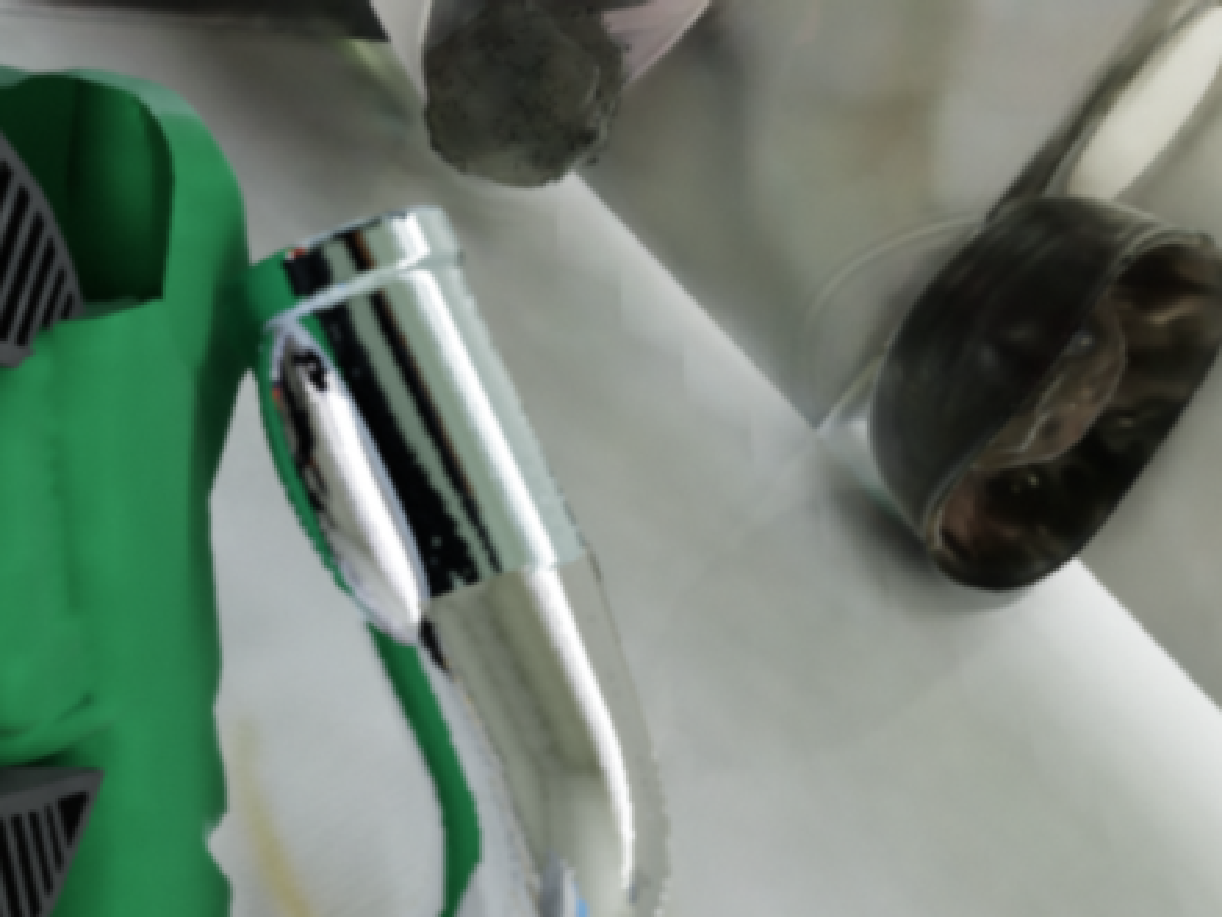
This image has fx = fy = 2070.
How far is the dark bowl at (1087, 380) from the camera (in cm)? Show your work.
True span ≈ 10.1 cm
Opposite edges: (922, 536), (1148, 213)
Apparent span = √((1148 - 922)² + (536 - 213)²) = 394 px
Distance from the camera = focal length · true span / apparent span = 2070 · 10.1 / 394 = 53.1 cm
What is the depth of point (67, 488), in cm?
16.8
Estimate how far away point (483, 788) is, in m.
0.201
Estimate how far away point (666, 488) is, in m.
0.510
